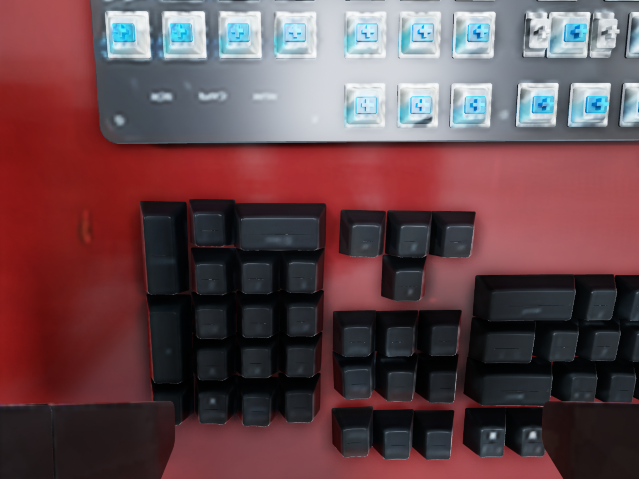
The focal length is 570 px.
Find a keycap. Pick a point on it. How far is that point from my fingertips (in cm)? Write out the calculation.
Where the fingertips would meet: pixel (358, 418), depth ≈ 13.5 cm
Keycap: pixel (496, 296), depth ≈ 23.3 cm
Ahead = object depth - fingertip depth = 23.3 - 13.5 = 9.8 cm
Right of the fingertips ≈ 6.3 cm
Down from the fingertips ≈ -1.9 cm
Distance = sqrt(ahead^2 + right^2 + down^2) = sqrt(9.8^2 + 6.3^2 + (-1.9)^2) = 11.8 cm
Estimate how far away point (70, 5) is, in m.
0.21
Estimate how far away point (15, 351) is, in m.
0.24
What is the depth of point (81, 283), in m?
0.23
